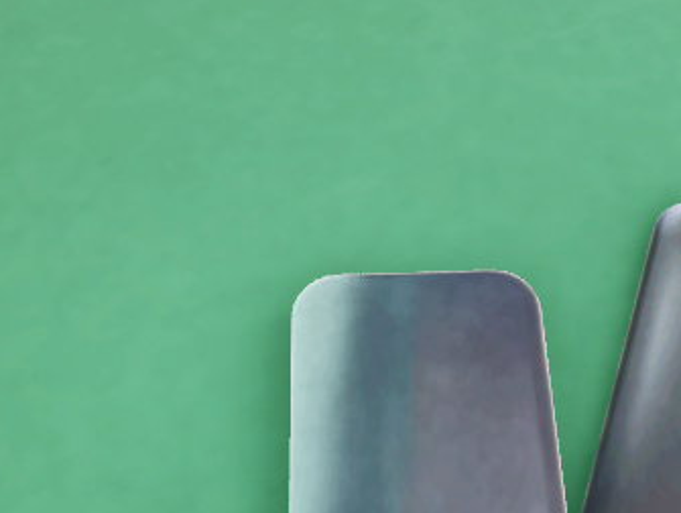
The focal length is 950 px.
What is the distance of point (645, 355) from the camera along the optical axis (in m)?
0.22

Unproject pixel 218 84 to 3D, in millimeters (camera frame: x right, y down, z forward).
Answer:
(-35, -49, 282)

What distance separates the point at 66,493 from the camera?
21.7cm

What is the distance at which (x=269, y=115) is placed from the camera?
275mm

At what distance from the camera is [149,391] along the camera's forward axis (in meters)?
0.23

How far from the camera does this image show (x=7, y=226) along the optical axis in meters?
0.26

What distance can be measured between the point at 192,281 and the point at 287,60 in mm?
78

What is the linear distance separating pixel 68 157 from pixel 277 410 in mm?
98

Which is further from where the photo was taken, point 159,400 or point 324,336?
point 159,400

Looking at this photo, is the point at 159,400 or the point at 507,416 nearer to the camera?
the point at 507,416

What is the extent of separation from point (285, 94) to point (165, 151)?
0.04 m

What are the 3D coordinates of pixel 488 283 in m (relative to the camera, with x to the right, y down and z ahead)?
(0.033, 0.006, 0.208)

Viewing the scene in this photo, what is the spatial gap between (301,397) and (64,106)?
0.430 ft

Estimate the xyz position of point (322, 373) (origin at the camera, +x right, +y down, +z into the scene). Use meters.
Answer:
(-0.004, 0.024, 0.198)

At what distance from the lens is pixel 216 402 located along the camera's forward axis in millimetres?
228

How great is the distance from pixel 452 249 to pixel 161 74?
0.336 ft

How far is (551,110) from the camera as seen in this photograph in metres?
0.27

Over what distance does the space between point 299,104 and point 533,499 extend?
0.14 meters

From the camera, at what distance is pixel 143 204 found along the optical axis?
0.26 m

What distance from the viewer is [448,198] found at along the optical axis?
257mm
